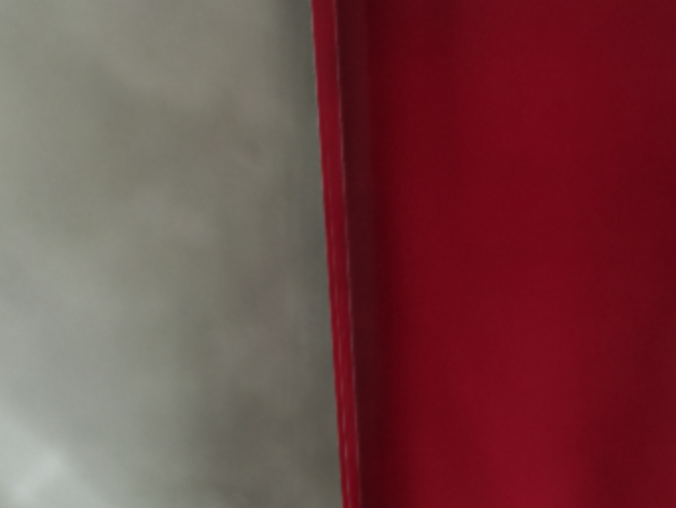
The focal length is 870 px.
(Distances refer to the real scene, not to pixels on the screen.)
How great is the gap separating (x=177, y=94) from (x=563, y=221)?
0.129 feet

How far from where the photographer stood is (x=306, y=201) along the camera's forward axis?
0.282 feet

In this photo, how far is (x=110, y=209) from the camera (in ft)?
0.284

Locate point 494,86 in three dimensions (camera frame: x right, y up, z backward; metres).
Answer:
(0.015, 0.016, -0.080)

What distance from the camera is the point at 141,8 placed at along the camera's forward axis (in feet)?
0.258

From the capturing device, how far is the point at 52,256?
0.291ft

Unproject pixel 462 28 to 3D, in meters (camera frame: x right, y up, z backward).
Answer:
(0.011, 0.020, -0.078)

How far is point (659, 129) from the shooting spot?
3.22 inches

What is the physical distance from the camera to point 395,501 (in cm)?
9.9

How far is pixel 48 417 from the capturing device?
3.79 inches

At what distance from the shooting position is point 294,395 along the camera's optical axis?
0.095 metres

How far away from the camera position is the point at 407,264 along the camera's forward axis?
0.287 ft

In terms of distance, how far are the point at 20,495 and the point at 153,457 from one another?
17 millimetres

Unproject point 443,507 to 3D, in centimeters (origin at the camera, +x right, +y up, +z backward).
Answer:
(1.2, -2.9, -10.0)
